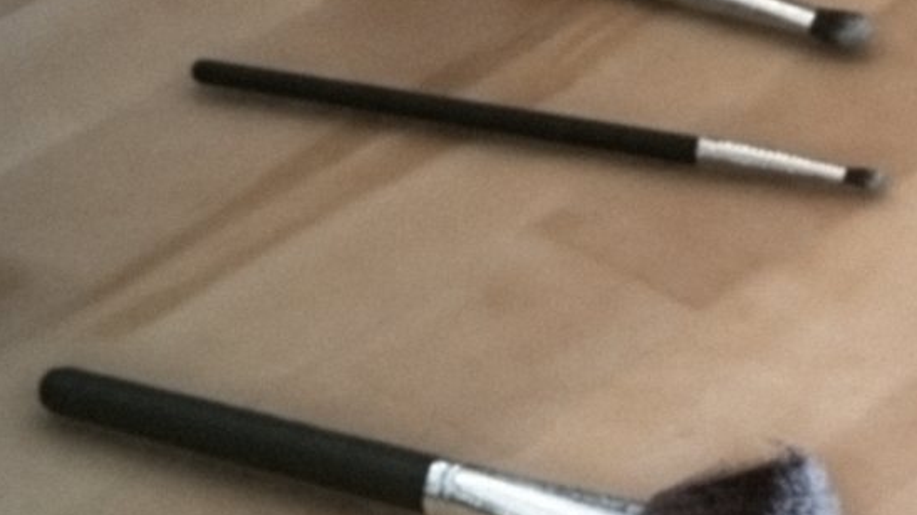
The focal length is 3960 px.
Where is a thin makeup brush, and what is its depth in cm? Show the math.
Location: (468, 114)
Opposite edges: (191, 69), (889, 181)
Size in the image = sqrt((889 - 191)^2 + (181 - 69)^2) = 707 px
Actual size ≈ 14.8 cm
Depth = focal length * actual size / size in the image = 3960 * 14.8 / 707 = 82.9 cm
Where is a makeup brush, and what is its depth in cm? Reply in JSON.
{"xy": [793, 14], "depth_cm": 86.5}
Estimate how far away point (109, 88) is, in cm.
83.2
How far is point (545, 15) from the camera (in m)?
0.87
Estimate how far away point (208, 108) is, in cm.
82.9
